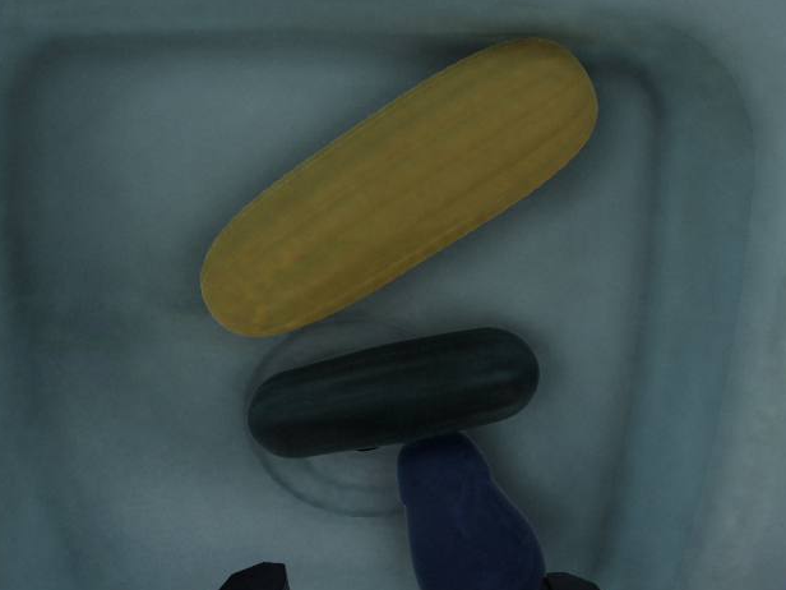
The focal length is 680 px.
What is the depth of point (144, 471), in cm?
17.0
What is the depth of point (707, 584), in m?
0.130
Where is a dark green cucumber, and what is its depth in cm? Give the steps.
Location: (467, 376)
Edge pixels: (247, 422), (538, 364)
Size in the image = √((538 − 247)² + (422 − 364)²) = 297 px
True size ≈ 6.9 cm
Distance from the camera = focal length × true size / size in the image = 680 × 6.9 / 297 = 15.8 cm
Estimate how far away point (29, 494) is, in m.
0.155
